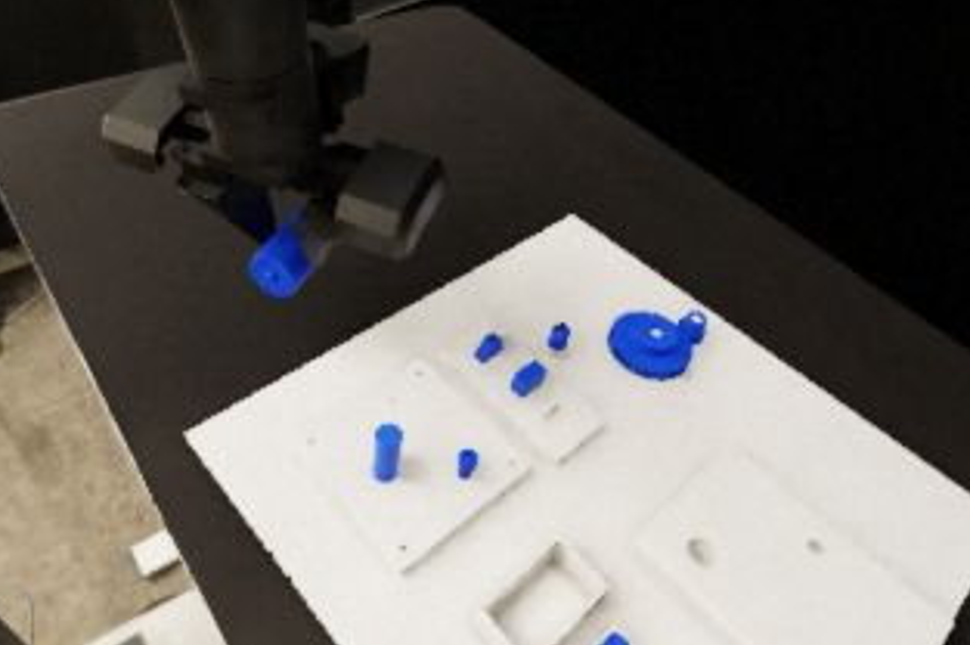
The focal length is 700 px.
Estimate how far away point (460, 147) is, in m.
0.700
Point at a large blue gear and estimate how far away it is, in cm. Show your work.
Position in the image: (652, 351)
Opposite edges: (610, 326), (687, 364)
Apparent size = √((687 - 610)² + (364 - 326)²) = 86 px
Actual size ≈ 6.2 cm
Depth = focal length × actual size / apparent size = 700 × 6.2 / 86 = 50.5 cm
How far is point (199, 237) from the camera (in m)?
0.576
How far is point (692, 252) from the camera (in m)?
0.624
